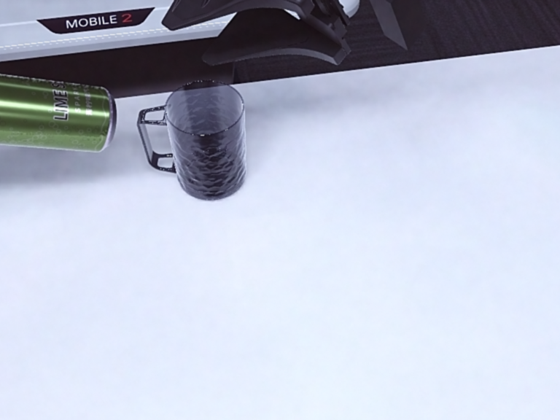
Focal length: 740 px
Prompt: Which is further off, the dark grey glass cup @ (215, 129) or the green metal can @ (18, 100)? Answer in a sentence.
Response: Of the dark grey glass cup @ (215, 129) and the green metal can @ (18, 100), the one farther from the camera is the dark grey glass cup.

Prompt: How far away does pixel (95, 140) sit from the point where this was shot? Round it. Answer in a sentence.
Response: From where the picture was taken, pixel (95, 140) is about 64 centimeters away.

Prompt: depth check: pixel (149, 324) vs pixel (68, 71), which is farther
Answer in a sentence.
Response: Given pixel (149, 324) and pixel (68, 71), the farther one from the lens is pixel (68, 71).

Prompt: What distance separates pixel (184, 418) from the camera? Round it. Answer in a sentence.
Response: The camera is separated from pixel (184, 418) by 62 centimeters.

